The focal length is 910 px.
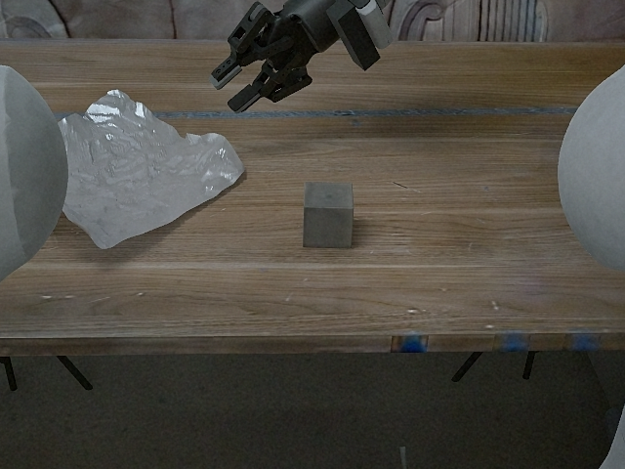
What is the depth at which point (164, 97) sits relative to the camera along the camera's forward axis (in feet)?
4.264

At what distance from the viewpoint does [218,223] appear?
1036mm

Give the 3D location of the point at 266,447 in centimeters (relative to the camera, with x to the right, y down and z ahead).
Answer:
(-9.5, 43.5, 187.2)

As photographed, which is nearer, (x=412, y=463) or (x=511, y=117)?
(x=511, y=117)

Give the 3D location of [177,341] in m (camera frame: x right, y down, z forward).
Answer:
(-0.130, 0.103, 0.878)

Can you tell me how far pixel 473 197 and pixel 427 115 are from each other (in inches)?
8.56

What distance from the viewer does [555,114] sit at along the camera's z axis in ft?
4.230

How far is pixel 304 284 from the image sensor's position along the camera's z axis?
946mm

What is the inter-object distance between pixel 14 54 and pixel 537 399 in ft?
4.257

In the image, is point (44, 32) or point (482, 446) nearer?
point (44, 32)

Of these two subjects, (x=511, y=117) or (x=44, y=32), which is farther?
(x=44, y=32)

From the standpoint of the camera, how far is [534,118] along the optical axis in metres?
1.277

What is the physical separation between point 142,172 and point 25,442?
3.223ft

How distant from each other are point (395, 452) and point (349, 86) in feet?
2.797

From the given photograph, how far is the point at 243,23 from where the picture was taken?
1.053 m

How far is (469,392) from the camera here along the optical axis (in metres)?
2.022

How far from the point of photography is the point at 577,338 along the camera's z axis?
2.953ft

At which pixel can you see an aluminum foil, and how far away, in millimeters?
(118,157), 1129 millimeters

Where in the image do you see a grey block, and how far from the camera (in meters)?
(323,202), 0.979 meters
